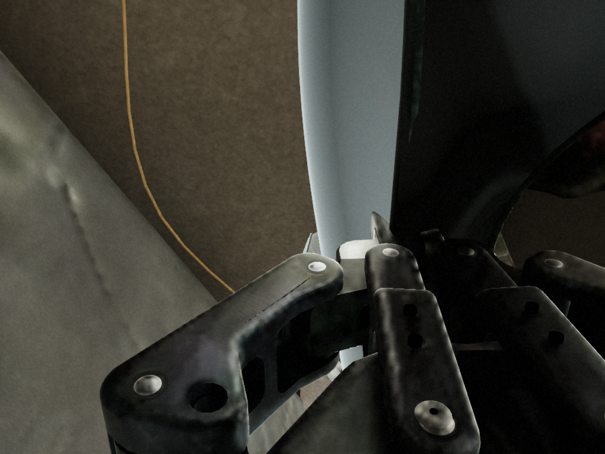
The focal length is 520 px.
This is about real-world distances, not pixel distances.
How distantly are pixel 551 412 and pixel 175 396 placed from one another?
0.057m

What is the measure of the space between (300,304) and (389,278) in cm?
2.0

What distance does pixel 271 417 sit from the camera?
82.1cm

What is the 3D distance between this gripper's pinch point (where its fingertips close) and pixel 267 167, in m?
0.651

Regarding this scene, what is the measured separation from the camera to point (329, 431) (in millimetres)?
78

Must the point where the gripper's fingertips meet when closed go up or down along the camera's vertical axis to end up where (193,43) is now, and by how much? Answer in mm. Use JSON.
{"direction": "up", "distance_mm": 245}

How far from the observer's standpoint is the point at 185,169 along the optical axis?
828 mm

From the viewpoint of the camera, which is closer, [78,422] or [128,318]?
[78,422]

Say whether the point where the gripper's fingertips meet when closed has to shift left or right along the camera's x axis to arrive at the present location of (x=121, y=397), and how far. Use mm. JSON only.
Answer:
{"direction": "left", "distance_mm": 56}

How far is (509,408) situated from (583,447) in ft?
0.043

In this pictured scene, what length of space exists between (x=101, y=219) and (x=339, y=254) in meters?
0.566

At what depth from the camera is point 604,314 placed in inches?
4.59

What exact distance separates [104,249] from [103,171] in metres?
0.129

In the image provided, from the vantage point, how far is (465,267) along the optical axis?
116 millimetres

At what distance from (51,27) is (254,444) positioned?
638 millimetres

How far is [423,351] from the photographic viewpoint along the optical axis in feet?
0.277

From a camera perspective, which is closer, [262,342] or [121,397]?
[121,397]

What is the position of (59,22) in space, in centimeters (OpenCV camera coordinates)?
(-32.6, -27.4, 70.2)

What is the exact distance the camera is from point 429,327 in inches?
3.56

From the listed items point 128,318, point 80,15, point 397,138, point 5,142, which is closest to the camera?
point 397,138

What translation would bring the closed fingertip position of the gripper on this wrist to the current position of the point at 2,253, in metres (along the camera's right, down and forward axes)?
(-0.300, 0.025, 0.302)

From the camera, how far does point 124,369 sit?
3.41 inches

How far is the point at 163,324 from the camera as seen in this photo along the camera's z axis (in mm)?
662

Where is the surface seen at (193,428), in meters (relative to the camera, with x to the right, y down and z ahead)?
(-0.016, 0.030, 0.077)

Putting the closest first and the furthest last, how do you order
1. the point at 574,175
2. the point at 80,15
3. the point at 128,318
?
1. the point at 574,175
2. the point at 128,318
3. the point at 80,15

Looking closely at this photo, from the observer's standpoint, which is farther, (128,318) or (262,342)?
(128,318)

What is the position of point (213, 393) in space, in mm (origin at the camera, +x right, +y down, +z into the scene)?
(-15, 27, 85)
